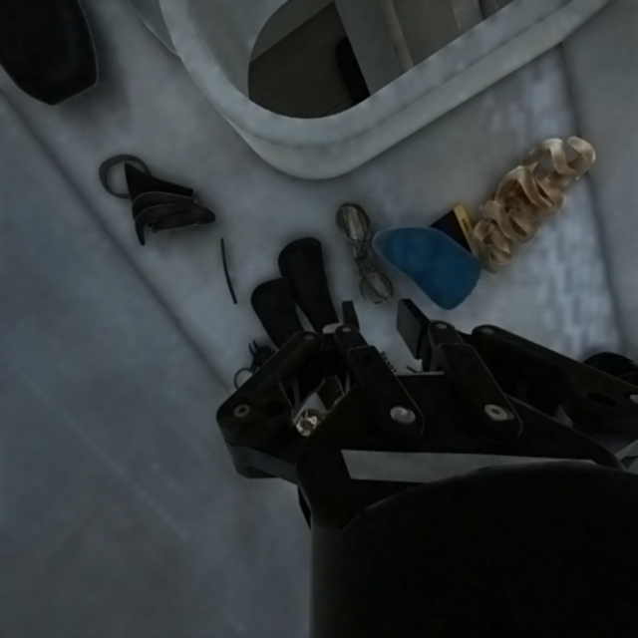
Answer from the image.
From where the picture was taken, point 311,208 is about 19 cm away.
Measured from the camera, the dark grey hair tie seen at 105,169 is 18 cm away.
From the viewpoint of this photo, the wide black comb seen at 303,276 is 20 cm away.
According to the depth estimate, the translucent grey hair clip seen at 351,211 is 18 cm from the camera.
